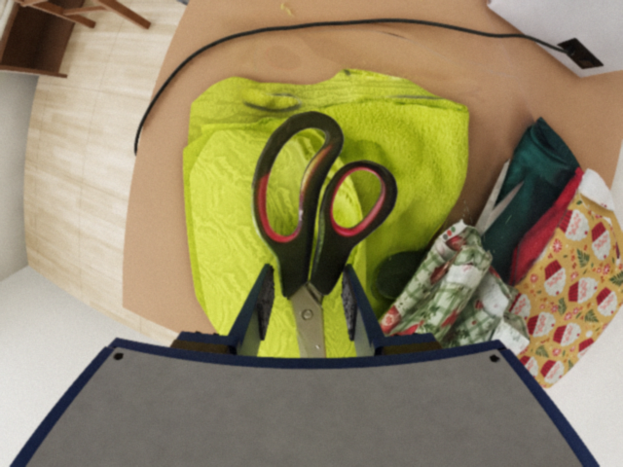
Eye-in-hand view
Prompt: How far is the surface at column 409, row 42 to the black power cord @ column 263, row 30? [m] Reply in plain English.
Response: About 0.138 m, straight-line.

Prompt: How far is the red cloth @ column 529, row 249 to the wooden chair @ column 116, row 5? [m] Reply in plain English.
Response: About 1.279 m, straight-line.

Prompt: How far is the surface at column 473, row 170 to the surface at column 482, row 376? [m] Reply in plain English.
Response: About 0.237 m, straight-line.

